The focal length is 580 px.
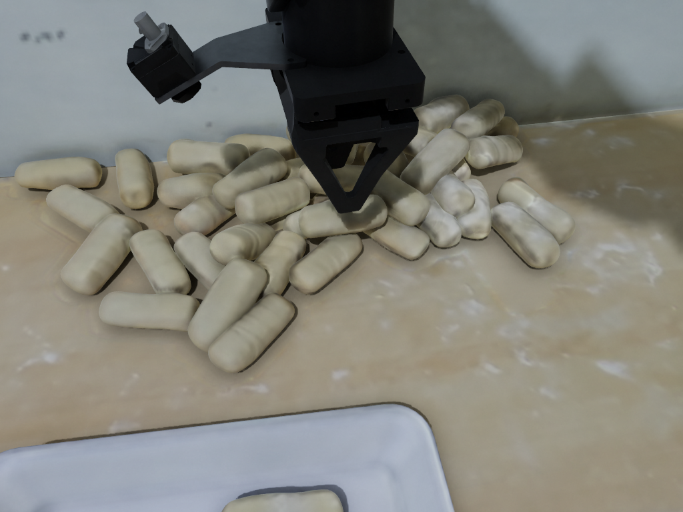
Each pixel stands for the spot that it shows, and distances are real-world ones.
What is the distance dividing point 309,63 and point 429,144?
0.190m

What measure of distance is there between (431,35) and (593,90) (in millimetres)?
182

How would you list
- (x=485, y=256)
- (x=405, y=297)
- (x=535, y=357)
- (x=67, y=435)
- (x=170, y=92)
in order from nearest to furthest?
(x=170, y=92) < (x=67, y=435) < (x=535, y=357) < (x=405, y=297) < (x=485, y=256)

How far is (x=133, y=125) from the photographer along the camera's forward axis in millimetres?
490

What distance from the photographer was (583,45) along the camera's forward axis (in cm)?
51.0

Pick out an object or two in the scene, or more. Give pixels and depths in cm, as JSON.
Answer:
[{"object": "dough roll", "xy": [241, 339], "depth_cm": 36.4}]

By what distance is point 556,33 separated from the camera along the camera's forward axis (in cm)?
49.7

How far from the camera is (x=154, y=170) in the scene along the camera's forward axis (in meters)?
0.513

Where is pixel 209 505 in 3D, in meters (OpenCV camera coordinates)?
(-0.072, 0.135, 0.313)

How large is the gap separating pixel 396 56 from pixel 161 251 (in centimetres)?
22.1

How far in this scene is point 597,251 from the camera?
44.9 cm

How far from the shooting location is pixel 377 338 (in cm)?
39.2

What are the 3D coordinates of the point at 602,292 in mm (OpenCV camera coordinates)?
(191, 27, 421)

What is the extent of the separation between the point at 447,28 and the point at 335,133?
241mm

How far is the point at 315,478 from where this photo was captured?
325mm

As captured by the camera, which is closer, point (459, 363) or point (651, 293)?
point (459, 363)

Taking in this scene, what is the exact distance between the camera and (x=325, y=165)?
0.313 meters

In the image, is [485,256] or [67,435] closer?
[67,435]
